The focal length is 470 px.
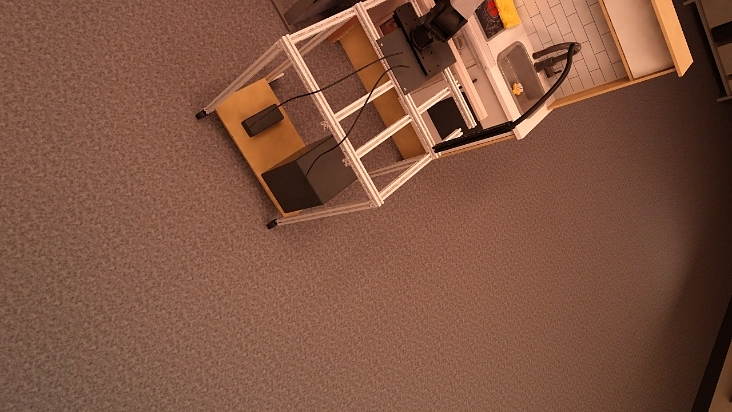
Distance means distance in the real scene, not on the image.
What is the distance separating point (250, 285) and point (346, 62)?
3.278 feet

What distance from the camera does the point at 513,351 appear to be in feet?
7.84

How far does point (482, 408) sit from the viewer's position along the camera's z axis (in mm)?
2210

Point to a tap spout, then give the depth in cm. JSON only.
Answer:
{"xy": [557, 48], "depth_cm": 146.5}

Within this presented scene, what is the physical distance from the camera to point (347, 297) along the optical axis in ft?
6.05

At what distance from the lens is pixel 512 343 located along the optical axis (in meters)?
2.39

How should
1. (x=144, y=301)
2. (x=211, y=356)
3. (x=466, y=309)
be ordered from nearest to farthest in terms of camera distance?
(x=144, y=301) < (x=211, y=356) < (x=466, y=309)

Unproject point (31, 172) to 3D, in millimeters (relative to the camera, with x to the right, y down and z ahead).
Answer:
(-922, -92, 1292)

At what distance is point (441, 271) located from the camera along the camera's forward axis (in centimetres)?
215.5

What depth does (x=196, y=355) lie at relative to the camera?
1.49 meters

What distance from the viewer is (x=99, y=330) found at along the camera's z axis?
52.86 inches

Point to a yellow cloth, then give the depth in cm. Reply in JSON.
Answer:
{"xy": [508, 11], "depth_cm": 157.8}

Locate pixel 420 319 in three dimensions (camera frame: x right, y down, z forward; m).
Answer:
(0.236, 0.494, 2.049)

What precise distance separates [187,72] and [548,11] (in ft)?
4.02

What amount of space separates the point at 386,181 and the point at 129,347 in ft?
3.76

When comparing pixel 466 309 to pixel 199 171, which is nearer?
pixel 199 171

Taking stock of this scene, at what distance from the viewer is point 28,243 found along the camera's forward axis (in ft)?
4.17

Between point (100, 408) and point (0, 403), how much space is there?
0.760 ft

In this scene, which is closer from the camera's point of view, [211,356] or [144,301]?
[144,301]
